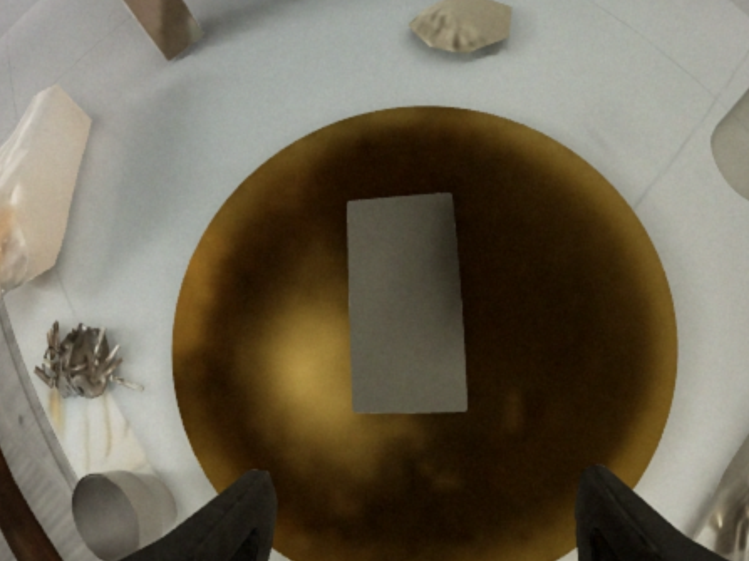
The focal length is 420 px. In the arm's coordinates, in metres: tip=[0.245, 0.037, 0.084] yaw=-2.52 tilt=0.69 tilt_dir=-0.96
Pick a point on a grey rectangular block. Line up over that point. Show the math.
Grey rectangular block: pixel (396, 329)
Spot straight below the gripper: (422, 441)
Gap right in the image ≈ -0.013 m
Gap up in the image ≈ 0.055 m
Image right, in the arm's axes = (cos(yaw), sin(yaw)) = (cos(-2.52), sin(-2.52)) = (-0.813, -0.582)
Image up, in the arm's axes = (-sin(yaw), cos(yaw)) = (0.582, -0.813)
Move = gap right · image right + gap up · image up = -0.013 · (-0.813, -0.582) + 0.055 · (0.582, -0.813) = (0.043, -0.037) m
New position = tip + move = (0.245, 0.037) + (0.043, -0.037) = (0.288, 0.000) m
Distance to move = √(0.043² + (-0.037)²) = 0.057 m
Lined up to begin with (within 0.02 m)? 0.057 ≥ 0.02, so no
